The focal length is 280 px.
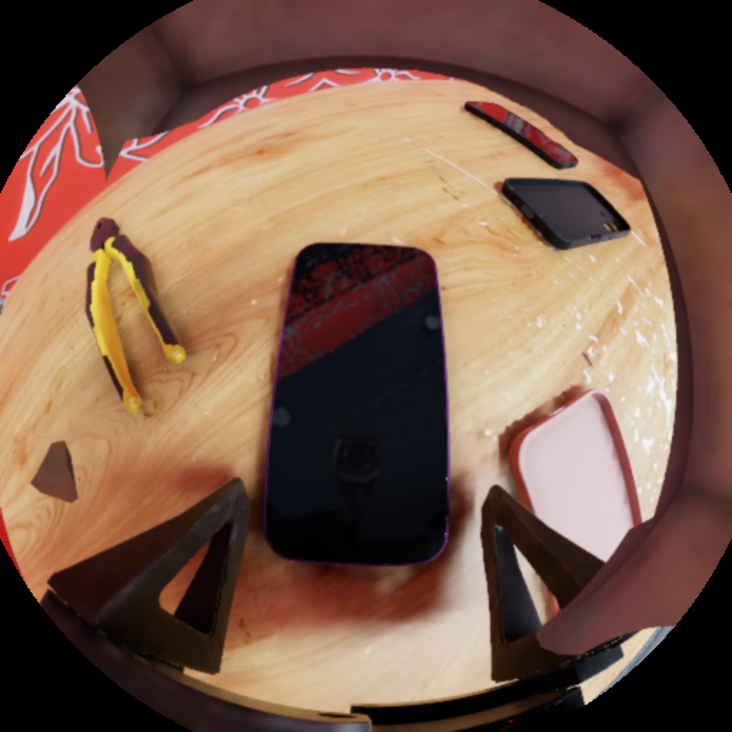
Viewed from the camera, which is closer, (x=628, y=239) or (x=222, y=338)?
(x=222, y=338)

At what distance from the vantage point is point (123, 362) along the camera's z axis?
4.32 inches

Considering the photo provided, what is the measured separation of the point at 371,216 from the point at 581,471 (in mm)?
186

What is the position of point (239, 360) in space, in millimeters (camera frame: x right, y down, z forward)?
(-59, -2, 122)

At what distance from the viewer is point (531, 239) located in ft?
0.510

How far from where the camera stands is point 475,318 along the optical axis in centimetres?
13.3

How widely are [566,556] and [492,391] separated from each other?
84mm

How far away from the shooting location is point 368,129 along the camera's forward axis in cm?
19.6

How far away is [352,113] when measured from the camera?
21.0 cm

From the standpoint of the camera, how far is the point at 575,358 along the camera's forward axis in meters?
0.129

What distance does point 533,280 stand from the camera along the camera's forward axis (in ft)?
0.471

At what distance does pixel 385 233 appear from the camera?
0.148 metres

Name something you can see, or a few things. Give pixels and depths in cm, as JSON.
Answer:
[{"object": "black phone case", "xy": [541, 200], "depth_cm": 16.9}]

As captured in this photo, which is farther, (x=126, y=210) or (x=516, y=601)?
(x=126, y=210)

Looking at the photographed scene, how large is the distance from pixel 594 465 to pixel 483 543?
7.9cm

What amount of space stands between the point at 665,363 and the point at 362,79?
0.544 metres

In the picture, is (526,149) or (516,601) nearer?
(516,601)

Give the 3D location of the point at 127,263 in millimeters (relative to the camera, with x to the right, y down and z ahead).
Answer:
(-145, -62, 118)
